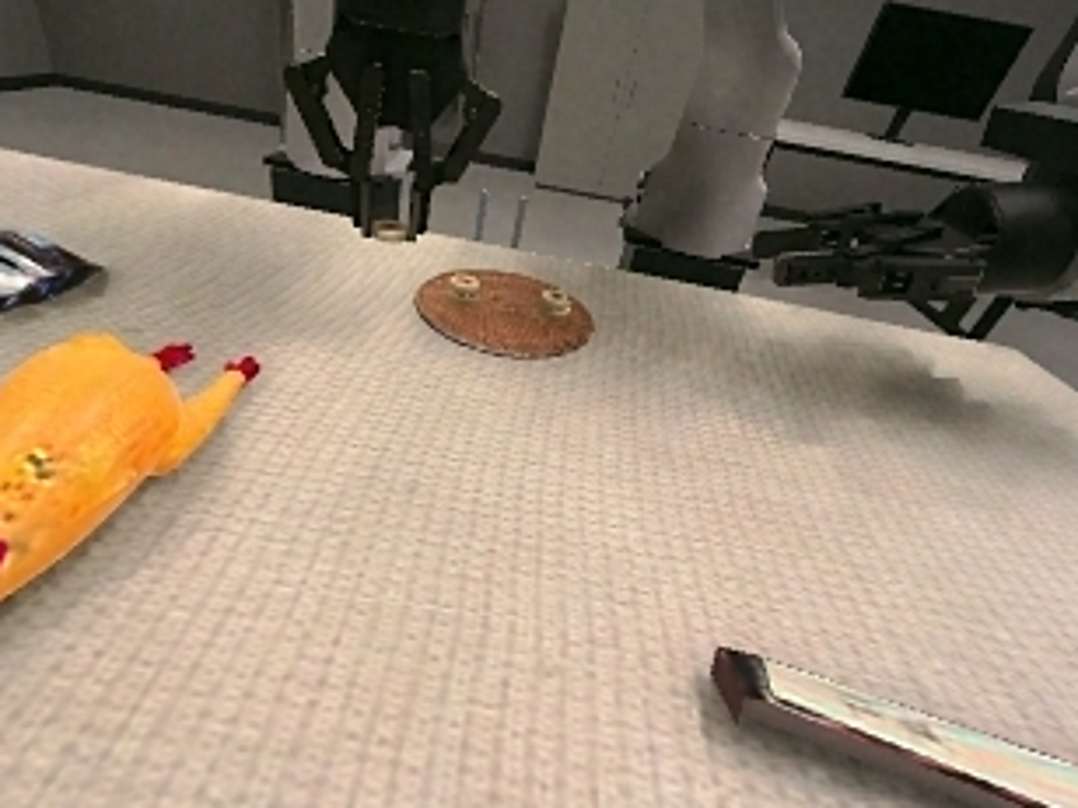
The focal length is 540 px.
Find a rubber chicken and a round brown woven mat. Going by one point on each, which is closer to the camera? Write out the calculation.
Rubber chicken: pixel (99, 431), depth ≈ 21.6 cm
Round brown woven mat: pixel (505, 330), depth ≈ 43.5 cm
Comparison: 21.6 < 43.5
Closer to the camera: rubber chicken
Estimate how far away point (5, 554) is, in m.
0.189
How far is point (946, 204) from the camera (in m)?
0.379
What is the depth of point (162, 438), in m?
0.245
